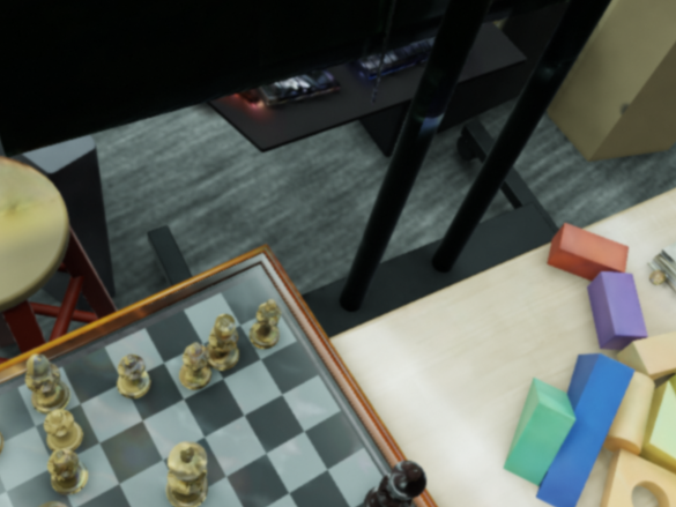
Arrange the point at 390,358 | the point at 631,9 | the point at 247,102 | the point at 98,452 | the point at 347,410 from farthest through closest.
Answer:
1. the point at 631,9
2. the point at 247,102
3. the point at 390,358
4. the point at 347,410
5. the point at 98,452

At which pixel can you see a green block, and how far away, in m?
[526, 460], 0.735 m

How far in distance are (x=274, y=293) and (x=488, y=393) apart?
0.234 metres

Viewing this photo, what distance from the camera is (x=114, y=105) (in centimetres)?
100.8

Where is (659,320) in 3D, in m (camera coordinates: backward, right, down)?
(-0.855, 0.353, 0.074)

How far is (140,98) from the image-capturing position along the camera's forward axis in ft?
3.347

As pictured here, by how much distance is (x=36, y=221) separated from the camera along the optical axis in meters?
1.050

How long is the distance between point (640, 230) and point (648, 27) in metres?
1.209

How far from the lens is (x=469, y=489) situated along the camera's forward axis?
0.726m

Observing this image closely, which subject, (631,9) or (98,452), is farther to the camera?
(631,9)

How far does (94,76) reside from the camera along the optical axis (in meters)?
0.947

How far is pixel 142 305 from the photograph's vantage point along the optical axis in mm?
745

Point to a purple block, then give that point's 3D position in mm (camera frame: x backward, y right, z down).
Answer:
(609,300), at (-812, 283, 49)

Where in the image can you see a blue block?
[586,438]

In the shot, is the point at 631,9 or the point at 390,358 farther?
the point at 631,9

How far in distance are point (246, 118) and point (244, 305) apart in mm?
579

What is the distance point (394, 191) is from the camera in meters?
1.354

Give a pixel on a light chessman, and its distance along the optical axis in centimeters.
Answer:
(67, 476), 61.3 centimeters

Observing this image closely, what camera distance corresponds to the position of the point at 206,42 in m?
0.991

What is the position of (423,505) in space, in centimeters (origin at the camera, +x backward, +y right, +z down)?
(-69.2, 7.5, 22.1)

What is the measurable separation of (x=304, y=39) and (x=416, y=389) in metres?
0.532
